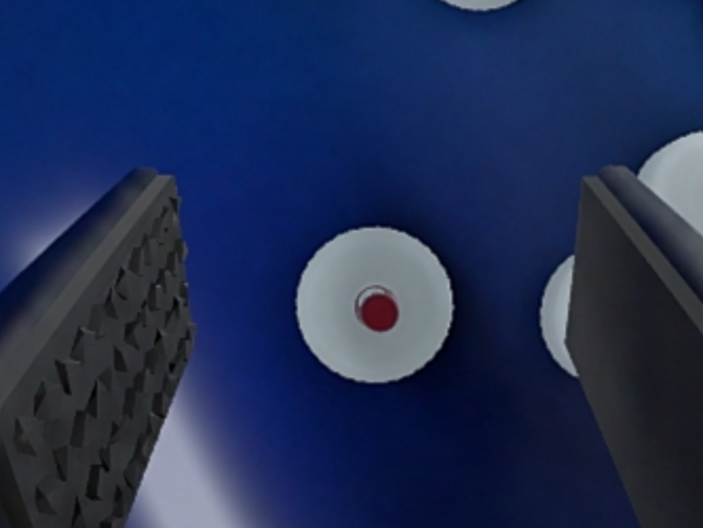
point-to-point distance the nozzle cap at (334, 338)–the point at (486, 446) (millimeters):
45
point-to-point distance the point at (630, 1)–the point at (296, 338) (millimeters):
119
point-to-point distance the point at (248, 404)–the point at (577, 11) (millimeters):
125
point-to-point distance the point at (13, 117)–the point at (136, 229) (millimeters):
122
